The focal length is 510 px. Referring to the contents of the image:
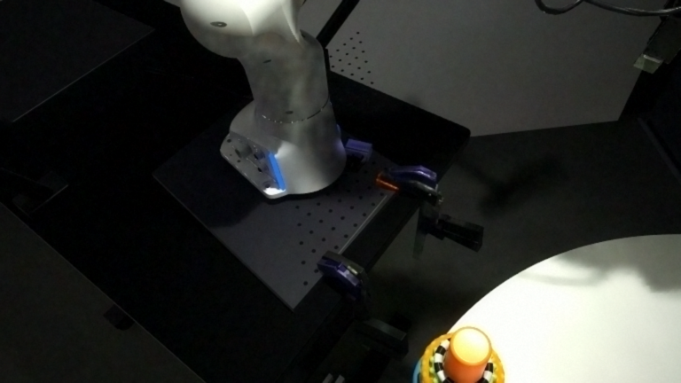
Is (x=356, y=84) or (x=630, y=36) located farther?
(x=630, y=36)

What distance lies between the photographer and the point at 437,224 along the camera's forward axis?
35.70 inches

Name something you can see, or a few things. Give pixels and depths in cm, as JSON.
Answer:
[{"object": "orange rod", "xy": [467, 348], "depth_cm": 47.7}, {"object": "striped ring", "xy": [440, 371], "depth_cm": 51.3}]

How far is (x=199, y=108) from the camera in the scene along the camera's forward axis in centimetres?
101.0

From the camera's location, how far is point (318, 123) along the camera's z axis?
28.96 inches

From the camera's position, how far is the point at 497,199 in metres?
2.063

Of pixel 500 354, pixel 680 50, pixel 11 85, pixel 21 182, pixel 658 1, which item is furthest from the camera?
pixel 680 50

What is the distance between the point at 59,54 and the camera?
1009 mm

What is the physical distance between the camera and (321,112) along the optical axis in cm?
72.7

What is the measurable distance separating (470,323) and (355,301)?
16.1 cm

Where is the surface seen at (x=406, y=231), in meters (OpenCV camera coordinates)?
(0.260, 0.159, 2.001)

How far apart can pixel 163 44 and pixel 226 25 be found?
728 mm

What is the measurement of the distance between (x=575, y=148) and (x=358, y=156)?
1.672 metres

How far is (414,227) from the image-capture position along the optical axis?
2011 millimetres

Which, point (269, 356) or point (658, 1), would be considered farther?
point (658, 1)

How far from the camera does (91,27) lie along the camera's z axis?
106.4 cm

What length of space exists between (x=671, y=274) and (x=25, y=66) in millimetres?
1174

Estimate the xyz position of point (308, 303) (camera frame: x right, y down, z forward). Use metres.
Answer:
(-0.046, 0.159, 0.722)
